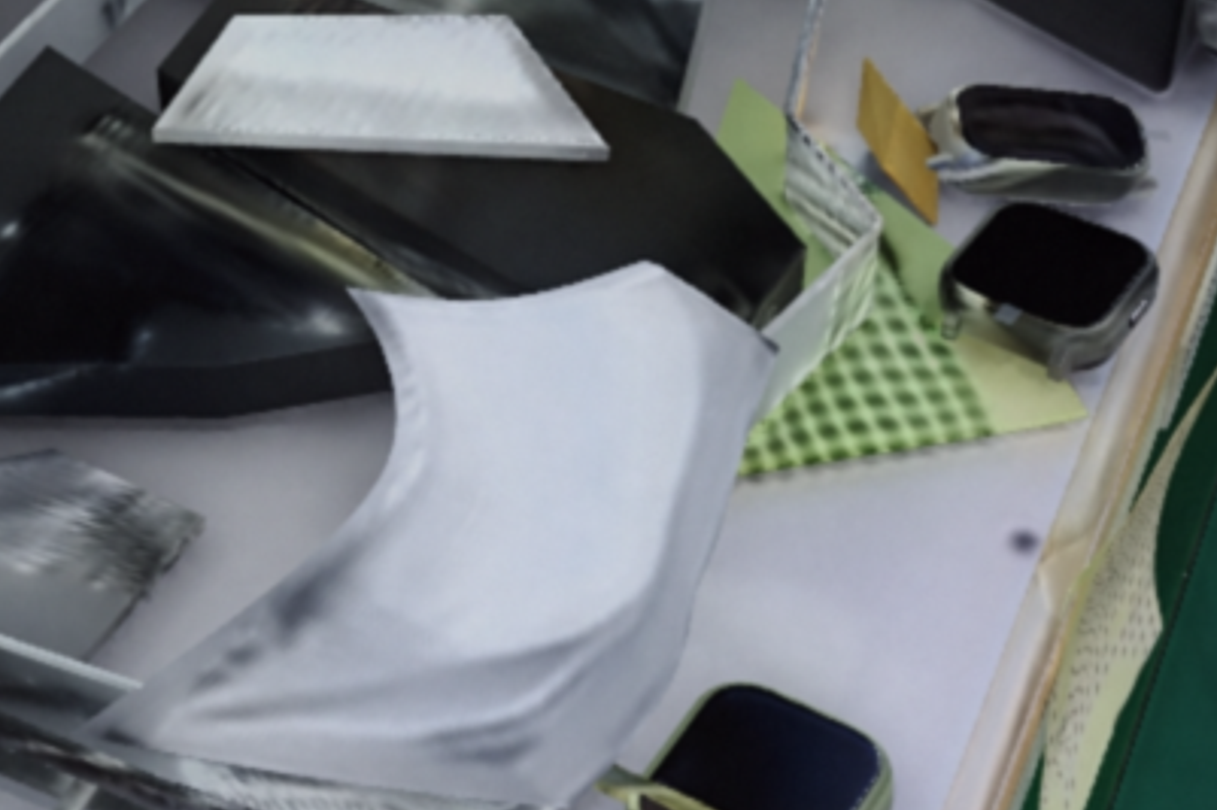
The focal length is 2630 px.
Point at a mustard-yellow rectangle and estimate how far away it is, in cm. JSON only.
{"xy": [896, 150], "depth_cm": 67.1}
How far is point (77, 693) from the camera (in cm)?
52.4
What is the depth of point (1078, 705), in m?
0.633
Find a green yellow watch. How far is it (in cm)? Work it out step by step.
Pixel: (720, 787)
Opposite edges: (616, 799), (895, 799)
Size in the image = 895 - 616 = 279 px
Real size: about 5.3 cm
Distance from the camera = focal length * real size / size in the image = 2630 * 5.3 / 279 = 50.0 cm
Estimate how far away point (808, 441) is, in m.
0.599
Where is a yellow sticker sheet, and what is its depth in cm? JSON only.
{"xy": [1130, 626], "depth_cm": 67.2}
